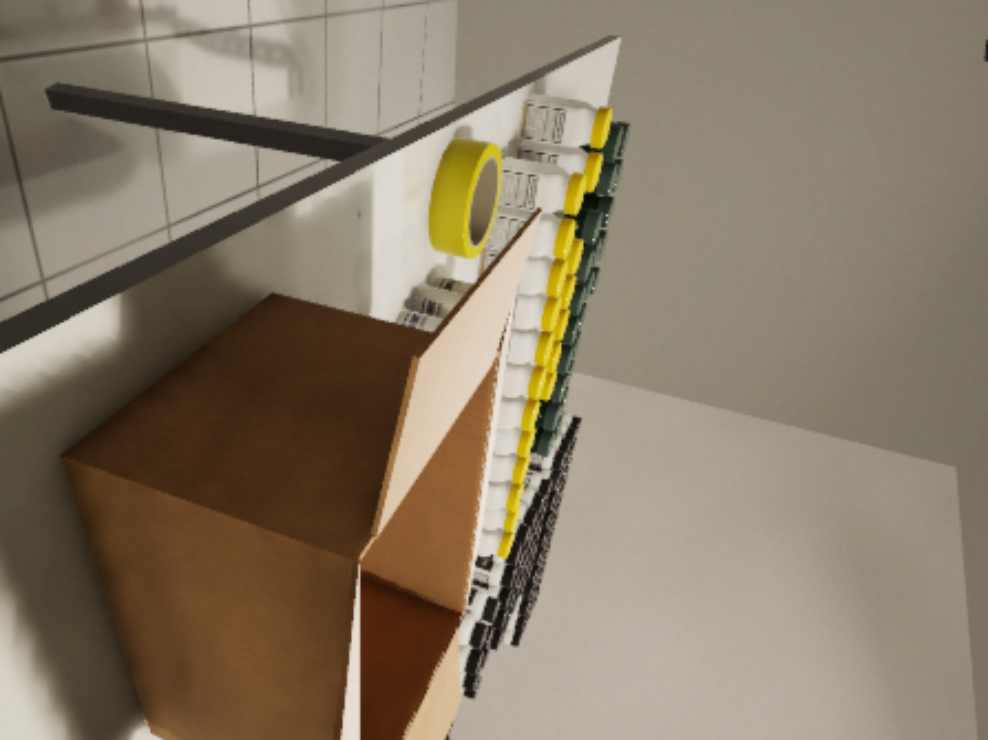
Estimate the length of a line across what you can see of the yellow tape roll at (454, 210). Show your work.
Physical size ≈ 10.5 cm
Edges: (452, 255), (476, 139)
Size in the image = √((476 - 452)² + (255 - 139)²) = 118 px
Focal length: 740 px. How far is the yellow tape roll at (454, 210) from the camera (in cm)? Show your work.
Distance from the camera = focal length × physical size / size in the image = 740 × 10.5 / 118 = 65.8 cm
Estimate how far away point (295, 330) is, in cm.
43.6
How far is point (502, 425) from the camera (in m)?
0.99
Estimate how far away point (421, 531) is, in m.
0.54
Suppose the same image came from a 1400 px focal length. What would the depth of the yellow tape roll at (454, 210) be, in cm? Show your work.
Distance from the camera = focal length × physical size / size in the image = 1400 × 10.5 / 118 = 124.6 cm
